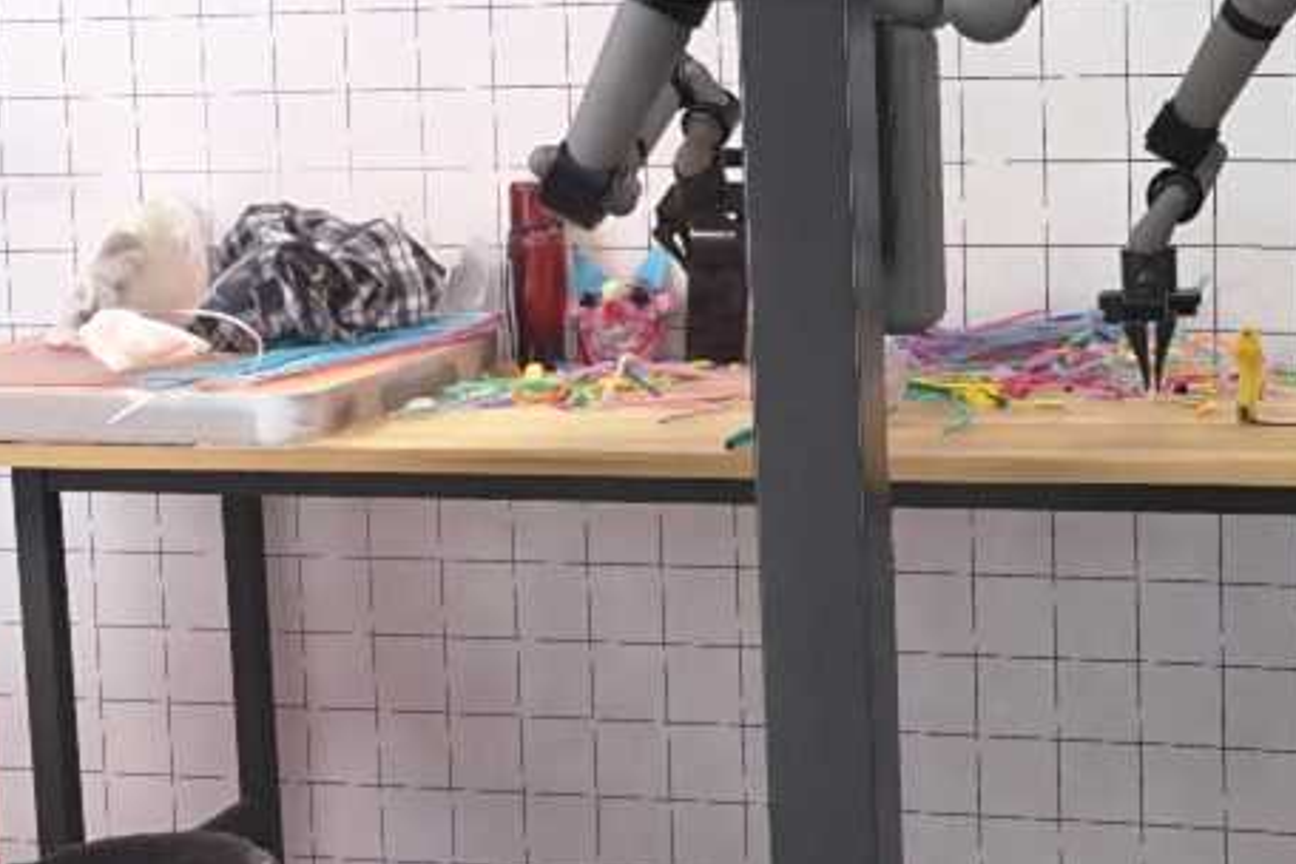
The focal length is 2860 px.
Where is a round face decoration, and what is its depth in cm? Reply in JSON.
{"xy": [606, 331], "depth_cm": 346.4}
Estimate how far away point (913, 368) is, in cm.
331.8
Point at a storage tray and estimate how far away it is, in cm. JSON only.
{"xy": [248, 410], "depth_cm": 302.5}
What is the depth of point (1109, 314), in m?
2.852
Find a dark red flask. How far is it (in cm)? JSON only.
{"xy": [538, 291], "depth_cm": 349.3}
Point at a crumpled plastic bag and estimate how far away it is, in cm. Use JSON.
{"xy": [140, 345], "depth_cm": 322.0}
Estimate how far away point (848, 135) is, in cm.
250.5
